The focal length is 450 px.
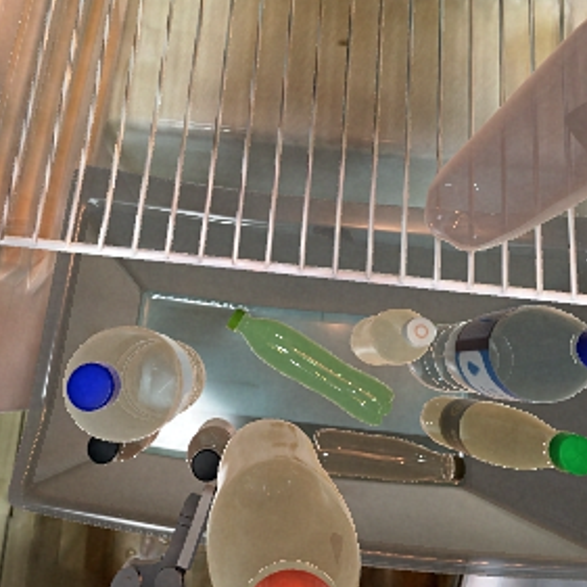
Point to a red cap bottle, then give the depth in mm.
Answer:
(255, 523), 172 mm

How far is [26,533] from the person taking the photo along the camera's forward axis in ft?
2.069

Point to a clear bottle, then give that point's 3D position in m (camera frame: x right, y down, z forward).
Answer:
(349, 448), at (0.061, 0.185, 0.559)

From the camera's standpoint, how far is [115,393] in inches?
10.98

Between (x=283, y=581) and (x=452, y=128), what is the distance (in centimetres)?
47.8

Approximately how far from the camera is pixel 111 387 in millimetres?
272

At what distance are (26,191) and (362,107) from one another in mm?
346

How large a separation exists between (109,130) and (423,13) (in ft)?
1.211

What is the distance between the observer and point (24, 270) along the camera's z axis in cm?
33.1

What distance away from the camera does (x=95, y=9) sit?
407 millimetres

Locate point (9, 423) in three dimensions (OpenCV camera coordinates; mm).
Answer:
(-445, 199, 655)

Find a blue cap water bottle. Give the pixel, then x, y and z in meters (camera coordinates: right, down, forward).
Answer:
(489, 354), at (0.165, 0.051, 0.413)

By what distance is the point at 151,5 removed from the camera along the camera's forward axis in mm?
473

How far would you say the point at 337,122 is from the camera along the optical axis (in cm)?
48.6

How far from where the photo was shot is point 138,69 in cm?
46.5

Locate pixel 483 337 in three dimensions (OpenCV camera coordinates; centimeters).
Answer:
(16.5, 3.8, 42.7)
